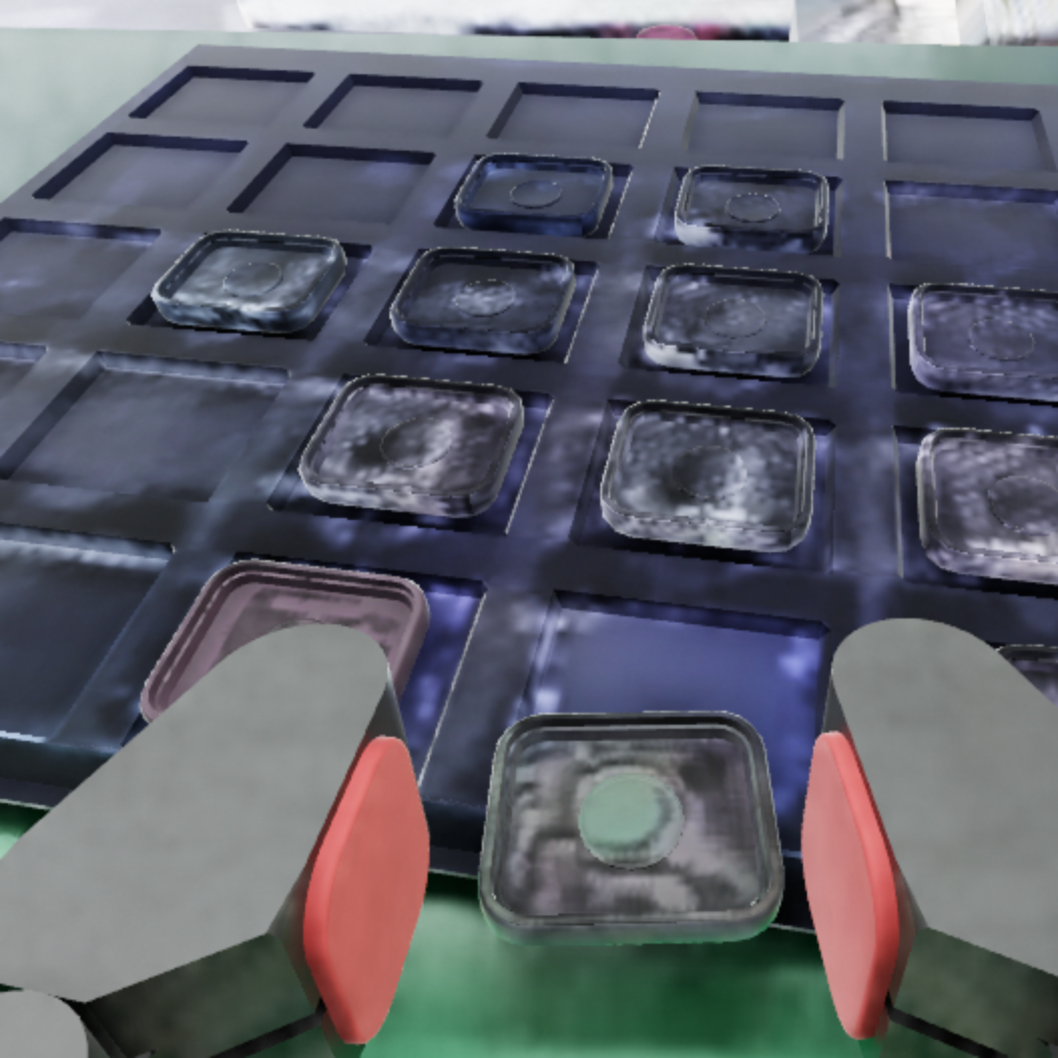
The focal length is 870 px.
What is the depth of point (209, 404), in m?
0.234
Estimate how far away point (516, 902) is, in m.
0.137
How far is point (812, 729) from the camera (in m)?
0.169
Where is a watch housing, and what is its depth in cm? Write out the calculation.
Location: (733, 316)
Opposite edges: (648, 312), (820, 327)
Span in pixels = sqrt((820 - 648)^2 + (327 - 312)^2) = 173 px
Actual span ≈ 4.7 cm
Distance = focal length * actual span / span in pixels = 870 * 4.7 / 173 = 23.6 cm
